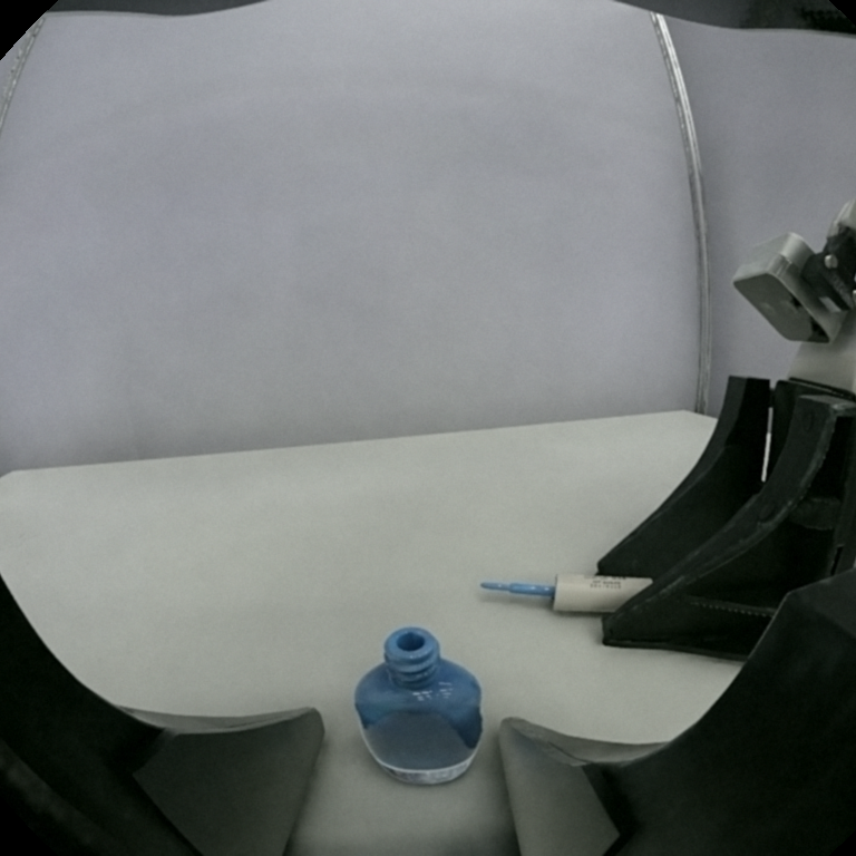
State the distance between the gripper fingertips and the spot at 343,488. Answer in centimetres. Say it as you would aloud.
twenty-four centimetres
which direction should the robot hand go, and how much, to face the spot at 229,437 straight on
Answer in centimetres. Say it as you would aloud.
left: twenty-five centimetres and up: one centimetre
How much approach distance remains between the fingertips and the spot at 229,437, in centimetres? Say it as you would aloud.
thirty-five centimetres
Check the distance from my fingertips to the spot at 420,550. Answer in centimetres. Say it as you would aloud.
thirteen centimetres
